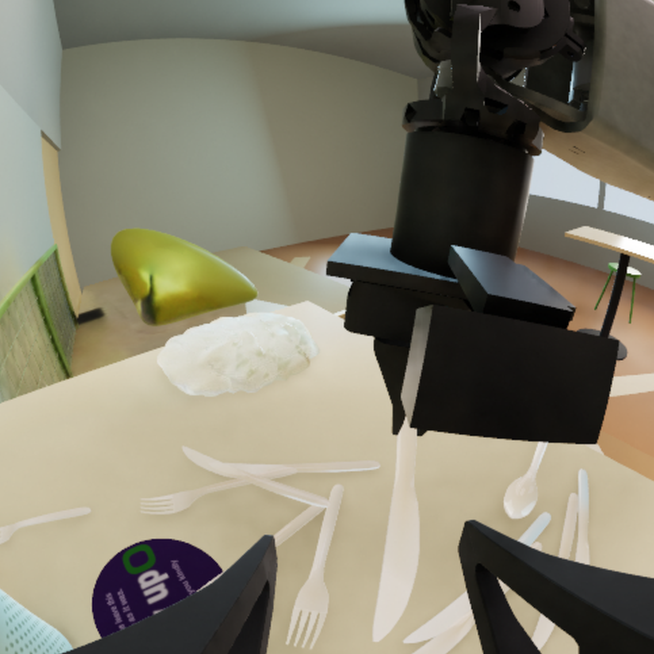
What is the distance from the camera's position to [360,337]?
51.9cm

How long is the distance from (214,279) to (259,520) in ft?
5.817

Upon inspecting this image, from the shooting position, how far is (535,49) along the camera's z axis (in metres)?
0.068

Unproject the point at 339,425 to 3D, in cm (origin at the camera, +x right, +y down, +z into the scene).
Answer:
(1.3, 10.7, 34.6)

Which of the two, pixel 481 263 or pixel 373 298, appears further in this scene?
pixel 373 298

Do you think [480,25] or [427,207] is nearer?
[480,25]

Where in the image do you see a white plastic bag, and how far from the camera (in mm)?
(272, 354), 414 mm

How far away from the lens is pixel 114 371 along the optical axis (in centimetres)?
43.8

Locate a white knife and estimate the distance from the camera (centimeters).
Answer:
(406,559), 11.4 centimeters

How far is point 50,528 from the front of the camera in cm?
19.3

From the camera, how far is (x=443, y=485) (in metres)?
0.265

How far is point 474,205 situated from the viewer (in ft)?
0.338

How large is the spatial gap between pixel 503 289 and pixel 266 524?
262 mm

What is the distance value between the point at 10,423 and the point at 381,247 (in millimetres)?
540

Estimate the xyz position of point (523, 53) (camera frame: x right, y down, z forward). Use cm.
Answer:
(6.7, -9.3, 7.0)

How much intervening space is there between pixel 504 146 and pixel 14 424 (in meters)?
0.590

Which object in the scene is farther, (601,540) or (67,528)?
(67,528)

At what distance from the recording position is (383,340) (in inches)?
5.06

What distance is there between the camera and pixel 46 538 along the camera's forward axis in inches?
7.19
